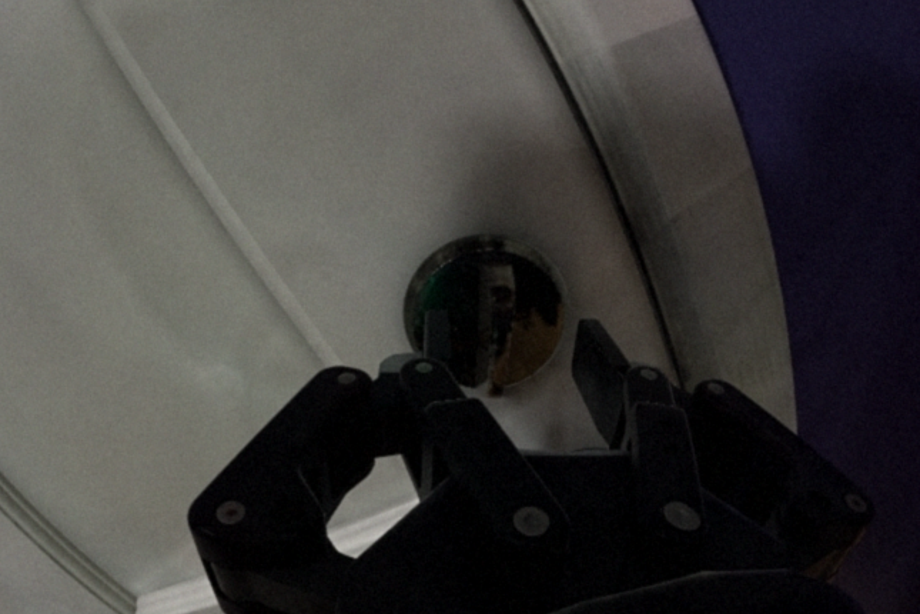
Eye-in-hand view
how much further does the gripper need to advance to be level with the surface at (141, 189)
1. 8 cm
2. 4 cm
2.
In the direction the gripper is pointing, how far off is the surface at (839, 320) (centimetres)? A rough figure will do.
2 cm
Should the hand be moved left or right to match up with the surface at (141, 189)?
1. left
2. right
1.
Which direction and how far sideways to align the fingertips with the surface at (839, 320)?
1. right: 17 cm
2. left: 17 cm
1.
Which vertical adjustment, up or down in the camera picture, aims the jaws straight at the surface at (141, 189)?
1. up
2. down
1.
